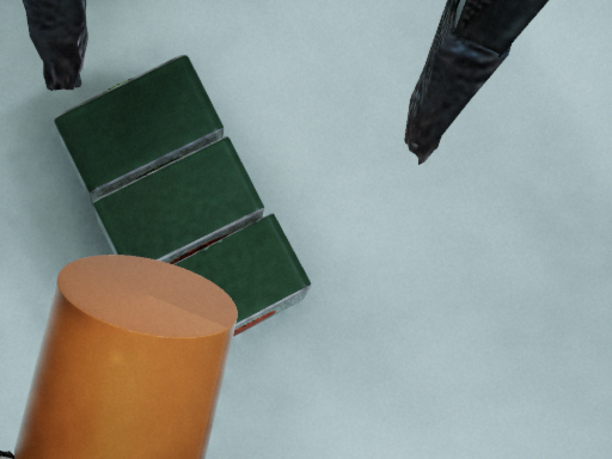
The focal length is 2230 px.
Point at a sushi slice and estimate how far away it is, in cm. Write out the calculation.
Location: (213, 177)
Endpoints: (108, 244), (248, 174)
Size in the image = √((248 - 108)² + (244 - 174)²) = 157 px
Actual size ≈ 3.8 cm
Distance from the camera = focal length · actual size / size in the image = 2230 · 3.8 / 157 = 54.0 cm
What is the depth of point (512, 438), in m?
0.582
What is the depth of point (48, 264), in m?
0.580
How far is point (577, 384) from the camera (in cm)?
58.5
